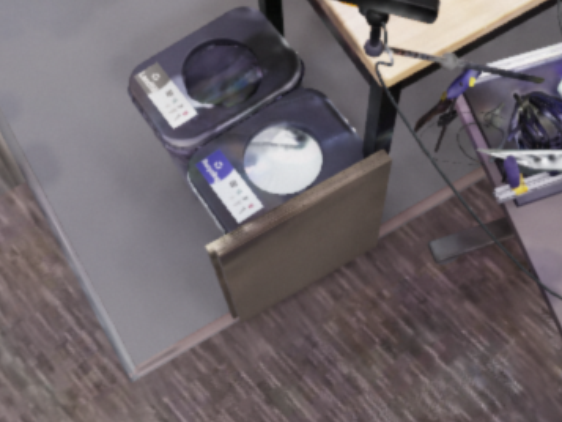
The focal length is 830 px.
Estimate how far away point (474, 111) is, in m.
1.719
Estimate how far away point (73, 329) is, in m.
2.495
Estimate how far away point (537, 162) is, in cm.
161.3
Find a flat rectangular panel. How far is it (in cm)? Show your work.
Position in the image: (284, 243)
Endpoints: (220, 286), (385, 195)
Apparent size = √((385 - 220)² + (286 - 195)²) = 188 px
Physical size ≈ 49.0 cm
Depth = focal length × physical size / apparent size = 830 × 49.0 / 188 = 216.3 cm
